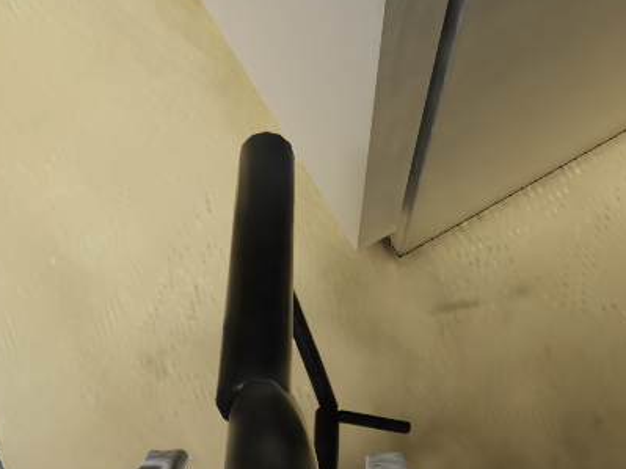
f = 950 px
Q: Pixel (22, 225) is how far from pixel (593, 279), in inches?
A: 10.1 in or so.
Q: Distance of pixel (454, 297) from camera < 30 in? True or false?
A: true
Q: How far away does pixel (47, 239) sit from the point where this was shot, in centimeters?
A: It's about 42.8 cm away.
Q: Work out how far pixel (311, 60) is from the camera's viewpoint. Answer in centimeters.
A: It's roughly 29.3 cm from the lens.
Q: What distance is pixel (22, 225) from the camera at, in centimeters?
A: About 43.0 cm from the camera.
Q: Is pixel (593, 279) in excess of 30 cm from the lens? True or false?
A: true
